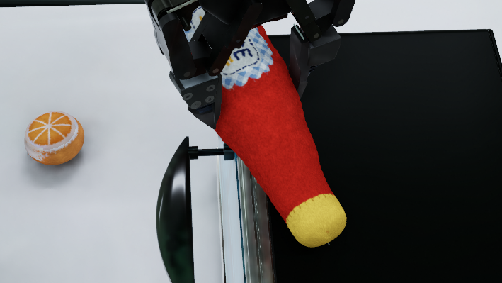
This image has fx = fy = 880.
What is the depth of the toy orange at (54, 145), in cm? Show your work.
Physical span ≈ 5.5 cm
Opposite edges: (54, 110), (54, 165)
Apparent span = 165 − 110 = 55 px
Distance = focal length × physical span / apparent span = 880 × 5.5 / 55 = 88.0 cm
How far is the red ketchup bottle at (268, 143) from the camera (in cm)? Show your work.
Physical span ≈ 5.2 cm
Opposite edges: (239, 156), (308, 128)
Apparent span = √((308 − 239)² + (156 − 128)²) = 74 px
Distance = focal length × physical span / apparent span = 880 × 5.2 / 74 = 61.8 cm
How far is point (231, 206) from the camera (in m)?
0.72
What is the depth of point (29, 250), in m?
0.83
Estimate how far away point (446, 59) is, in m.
0.75
